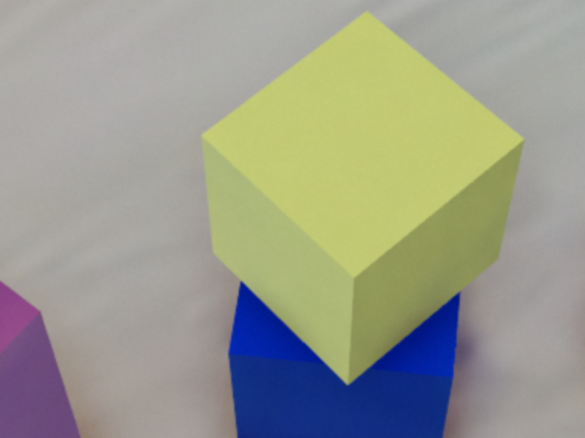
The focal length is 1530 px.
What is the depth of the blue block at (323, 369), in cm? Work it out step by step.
Actual size: about 3.0 cm
Endpoints: (229, 361), (451, 381)
Size in pixels = sqrt((451 - 229)^2 + (381 - 361)^2) = 223 px
Depth = focal length * actual size / size in pixels = 1530 * 3.0 / 223 = 20.6 cm
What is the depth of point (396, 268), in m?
0.186
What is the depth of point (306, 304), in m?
0.197
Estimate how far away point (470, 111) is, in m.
0.189
